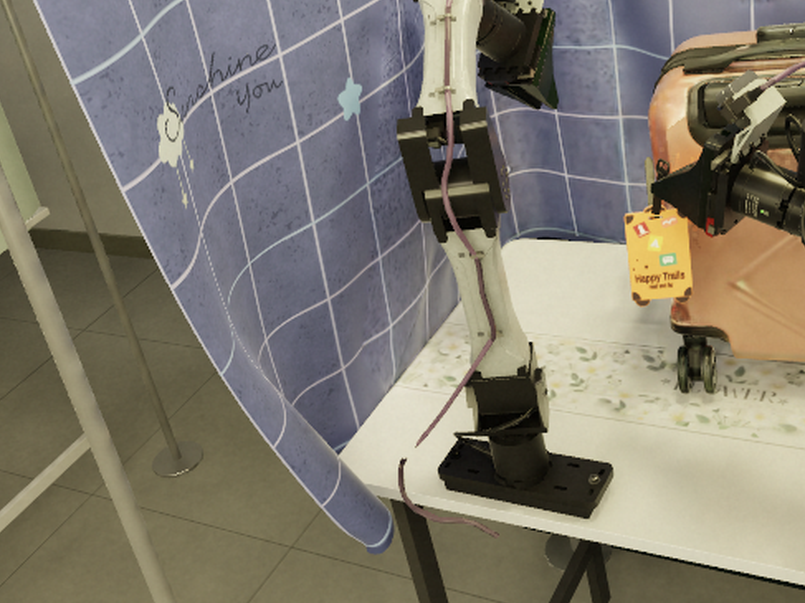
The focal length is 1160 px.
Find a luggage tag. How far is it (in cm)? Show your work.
Location: (655, 273)
Edge pixels: (649, 157), (663, 298)
Span in pixels = √((663 - 649)² + (298 - 157)²) = 142 px
Actual span ≈ 15.9 cm
Distance = focal length · actual span / span in pixels = 1160 · 15.9 / 142 = 129.9 cm
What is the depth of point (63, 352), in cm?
111.2
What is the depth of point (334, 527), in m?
2.491
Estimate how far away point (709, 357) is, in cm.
140.0
